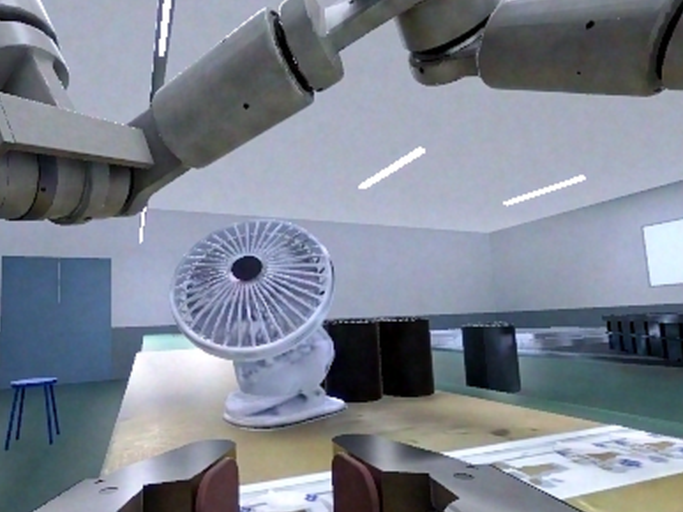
Input: How far is the white label strip at (535, 451) from where the picture was taken?
Output: 230 mm
Input: How far is point (562, 341) from where the picture was taken?
Output: 984 mm
Input: How far is point (408, 507) from where the picture was taken?
Output: 107 mm
Input: How far is point (480, 348) from where the picture was taken?
Output: 485 mm
